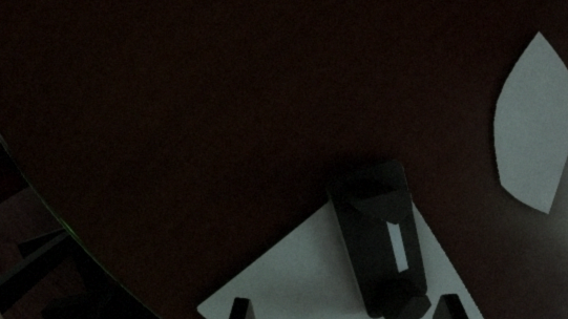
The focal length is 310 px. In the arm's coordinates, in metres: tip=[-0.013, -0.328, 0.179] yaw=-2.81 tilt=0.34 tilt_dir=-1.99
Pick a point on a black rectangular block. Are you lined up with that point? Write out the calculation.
Black rectangular block: pixel (387, 292)
Where the gripper would land: (308, 226)
Offset right in the picture ≈ 0.063 m
Offset up in the picture ≈ -0.058 m
Picture right, in the arm's axes = (cos(yaw), sin(yaw)) = (cos(-2.81), sin(-2.81)) = (-0.946, -0.326)
Picture up, in the arm's axes = (-sin(yaw), cos(yaw)) = (0.326, -0.946)
Move = offset right * picture right + offset up * picture up = 0.063 * (-0.946, -0.326) + (-0.058) * (0.326, -0.946) = (-0.079, 0.034) m
Target = tip + move = (-0.013, -0.328) + (-0.079, 0.034) = (-0.092, -0.294) m
Distance to move = sqrt((-0.079)^2 + 0.034^2) = 0.086 m
Lined up (within 0.02 m)? 0.086 >= 0.02, so no
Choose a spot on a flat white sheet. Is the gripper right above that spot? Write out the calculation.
Flat white sheet: pixel (534, 98)
Where the gripper would land: (308, 226)
Offset right in the picture ≈ 0.251 m
Offset up in the picture ≈ 0.115 m
Picture right, in the arm's axes = (cos(yaw), sin(yaw)) = (cos(-2.81), sin(-2.81)) = (-0.946, -0.326)
Picture up, in the arm's axes = (-sin(yaw), cos(yaw)) = (0.326, -0.946)
Move = offset right * picture right + offset up * picture up = 0.251 * (-0.946, -0.326) + 0.115 * (0.326, -0.946) = (-0.200, -0.191) m
Target = tip + move = (-0.013, -0.328) + (-0.200, -0.191) = (-0.213, -0.519) m
Distance to move = sqrt((-0.200)^2 + (-0.191)^2) = 0.277 m
Lined up (within 0.02 m)? 0.277 >= 0.02, so no
